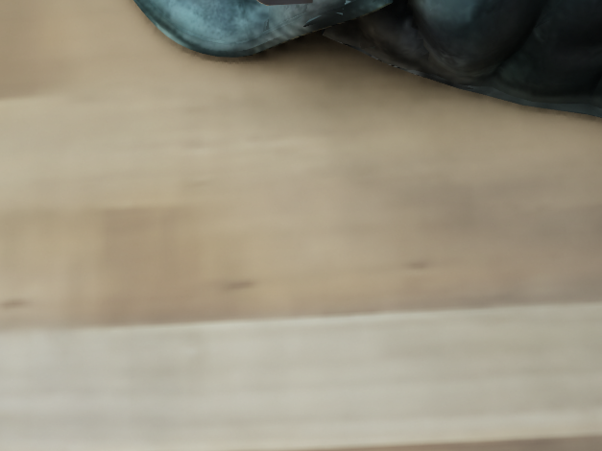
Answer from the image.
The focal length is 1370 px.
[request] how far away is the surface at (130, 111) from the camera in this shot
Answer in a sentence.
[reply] The camera is separated from the surface at (130, 111) by 11.6 in.
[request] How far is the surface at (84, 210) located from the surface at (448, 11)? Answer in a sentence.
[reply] The 3D distance between the surface at (84, 210) and the surface at (448, 11) comes to 3.4 in.
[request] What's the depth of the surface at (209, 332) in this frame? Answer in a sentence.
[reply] From the lens, the surface at (209, 332) is about 11.1 in away.
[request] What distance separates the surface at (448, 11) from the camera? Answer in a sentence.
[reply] The camera is separated from the surface at (448, 11) by 10.5 in.
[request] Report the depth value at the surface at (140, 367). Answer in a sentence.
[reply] The distance from the camera to the surface at (140, 367) is 11.1 in.
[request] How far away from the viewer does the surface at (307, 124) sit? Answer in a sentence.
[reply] The camera's distance to the surface at (307, 124) comes out to 11.6 in.
